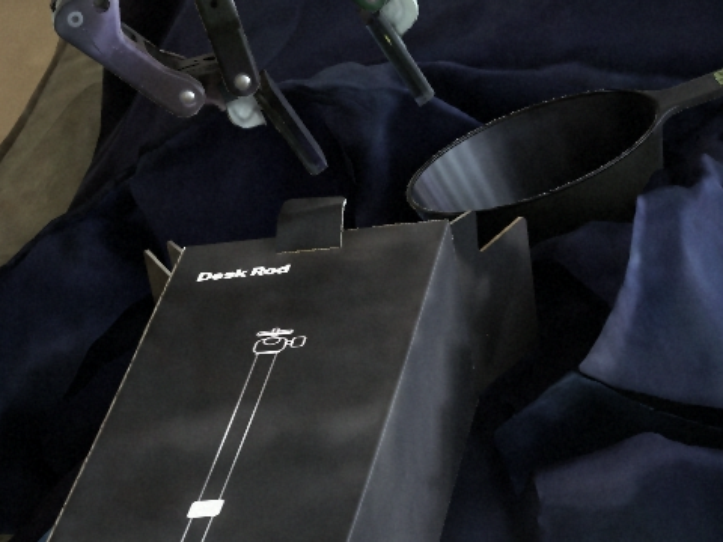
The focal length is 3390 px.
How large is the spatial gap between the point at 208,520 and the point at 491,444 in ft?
0.466

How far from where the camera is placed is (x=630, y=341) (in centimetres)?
101.5

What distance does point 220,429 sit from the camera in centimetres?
96.0

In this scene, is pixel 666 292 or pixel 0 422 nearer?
pixel 666 292

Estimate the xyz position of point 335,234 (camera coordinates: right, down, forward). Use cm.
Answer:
(-0.8, -1.2, 105.8)

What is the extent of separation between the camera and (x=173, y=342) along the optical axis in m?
1.016

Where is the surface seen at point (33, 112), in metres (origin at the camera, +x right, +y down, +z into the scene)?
(-0.166, -0.081, 1.718)

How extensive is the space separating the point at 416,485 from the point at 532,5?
354mm

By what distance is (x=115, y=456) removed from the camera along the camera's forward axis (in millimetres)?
957

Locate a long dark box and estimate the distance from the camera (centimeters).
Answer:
(327,374), 98.0 centimeters

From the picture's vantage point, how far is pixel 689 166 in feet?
3.713

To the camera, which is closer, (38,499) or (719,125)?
(719,125)

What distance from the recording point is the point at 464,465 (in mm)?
1079

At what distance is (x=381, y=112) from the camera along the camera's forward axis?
1248mm

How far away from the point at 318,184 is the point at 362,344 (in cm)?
28.7

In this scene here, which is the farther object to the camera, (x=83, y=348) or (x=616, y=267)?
(x=83, y=348)

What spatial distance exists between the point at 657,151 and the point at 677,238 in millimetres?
140

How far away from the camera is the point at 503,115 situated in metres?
1.248
